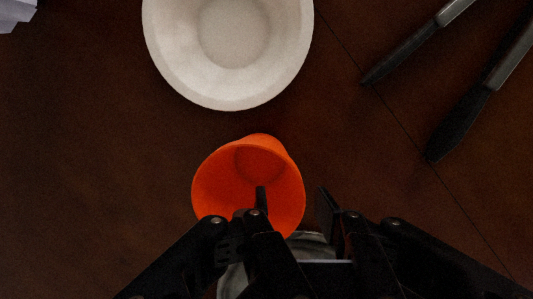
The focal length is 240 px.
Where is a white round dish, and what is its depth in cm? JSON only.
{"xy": [244, 20], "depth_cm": 21.4}
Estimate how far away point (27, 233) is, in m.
0.299
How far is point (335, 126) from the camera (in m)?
0.235
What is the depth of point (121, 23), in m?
0.226
